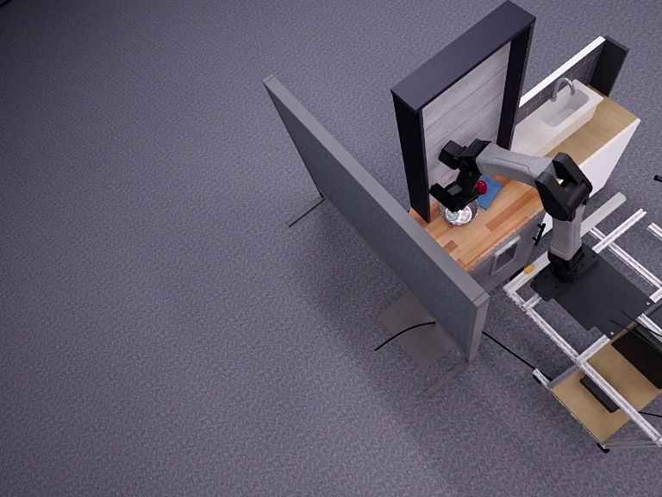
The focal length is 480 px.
By my estimate, the white cupboard at (602, 165) is 1.77 m from the camera.
The depth at pixel (92, 427) is 2.19 m.
Pixel (345, 322) lies at roughly 2.11 m from the camera.
The direct distance between pixel (489, 192) and the white cupboard at (602, 165) works out to 0.57 m.
Comparing pixel (489, 192) and pixel (238, 289), the more distant object is pixel (238, 289).
The distance between the lens and pixel (287, 332) is 2.15 m.
Of pixel (520, 194) and pixel (357, 79), nearest the camera position is pixel (520, 194).
